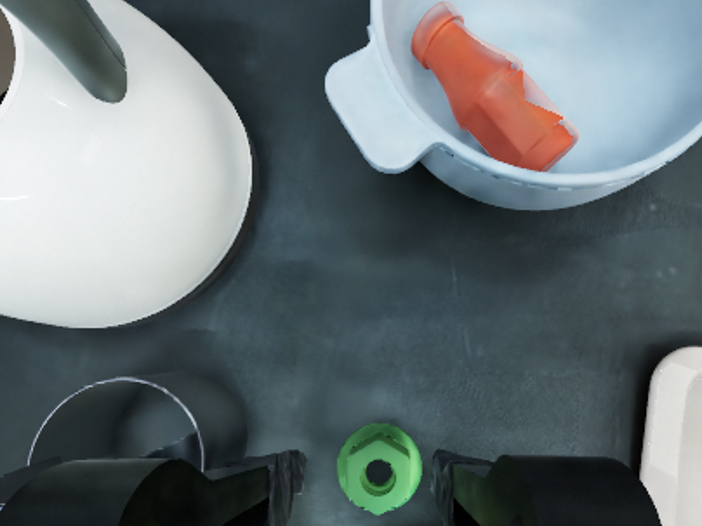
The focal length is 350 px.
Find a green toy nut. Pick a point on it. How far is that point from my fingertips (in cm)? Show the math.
Where the fingertips would meet: at (368, 469), depth ≈ 12.7 cm
Green toy nut: at (397, 452), depth ≈ 13.1 cm
Forward = object depth − fingertip depth = 13.1 − 12.7 = 0.4 cm
Right of the fingertips ≈ 1.0 cm
Down from the fingertips ≈ -0.5 cm
Straight-line distance = √(forward² + right² + down²) = √(0.4² + 1.0² + (-0.5)²) = 1.2 cm
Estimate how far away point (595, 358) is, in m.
0.150
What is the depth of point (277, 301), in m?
0.151
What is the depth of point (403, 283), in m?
0.153
